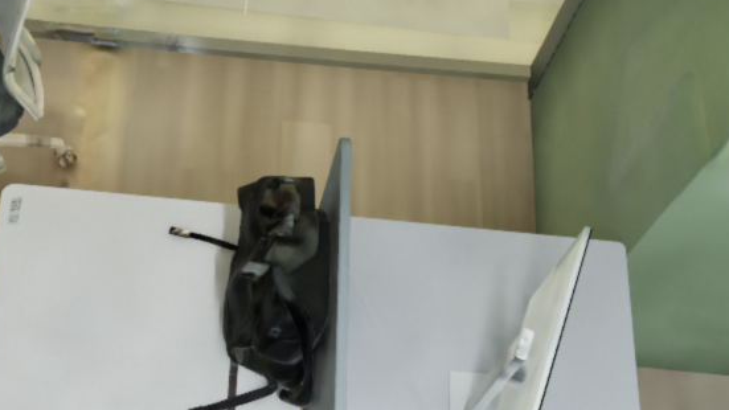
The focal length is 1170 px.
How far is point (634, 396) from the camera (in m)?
2.81
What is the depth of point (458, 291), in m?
2.88
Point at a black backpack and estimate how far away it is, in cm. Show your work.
Position in the image: (270, 267)
Opposite edges: (245, 185), (267, 395)
Apparent size = sqrt((267 - 245)**2 + (395 - 185)**2) = 211 px
Actual size ~ 48.5 cm
Depth = focal length * actual size / apparent size = 1170 * 48.5 / 211 = 268.9 cm
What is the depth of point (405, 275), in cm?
289.1
